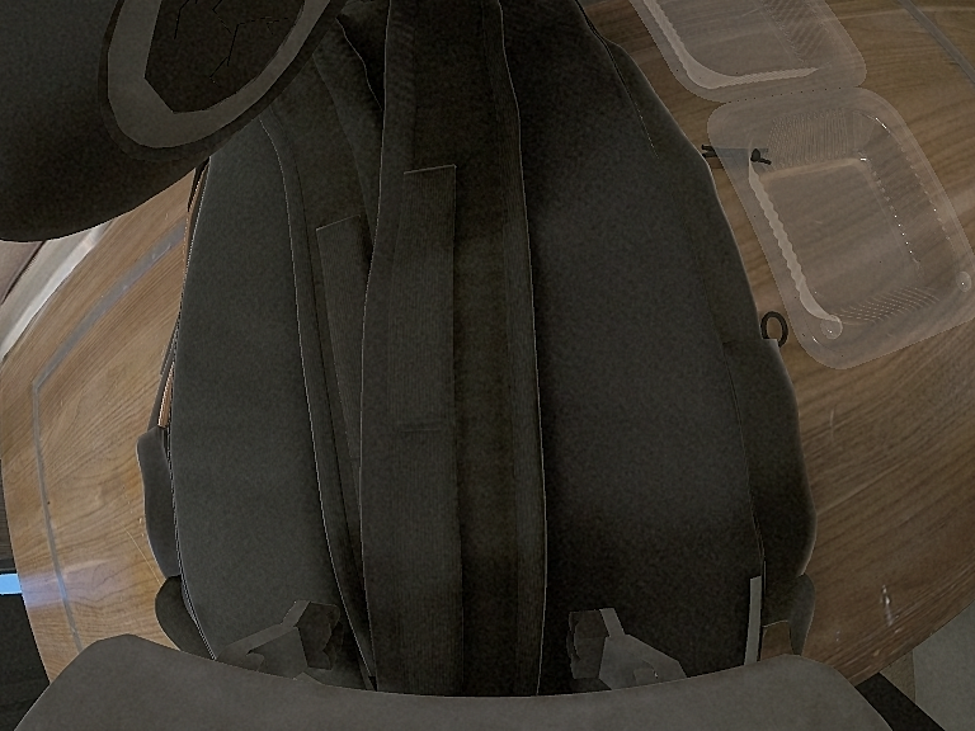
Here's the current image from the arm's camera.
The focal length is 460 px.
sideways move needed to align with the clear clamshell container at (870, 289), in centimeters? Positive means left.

-21.6

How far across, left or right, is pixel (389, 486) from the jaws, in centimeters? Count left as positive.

+1.9

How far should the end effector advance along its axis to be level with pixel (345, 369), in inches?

1.8

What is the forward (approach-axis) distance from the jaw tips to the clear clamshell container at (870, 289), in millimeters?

58

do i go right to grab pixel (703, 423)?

Yes.

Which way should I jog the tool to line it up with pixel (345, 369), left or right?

left

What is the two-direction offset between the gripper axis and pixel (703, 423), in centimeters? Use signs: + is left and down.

[-8.9, -6.5]

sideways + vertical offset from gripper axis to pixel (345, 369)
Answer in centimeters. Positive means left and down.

[+4.4, -8.2]

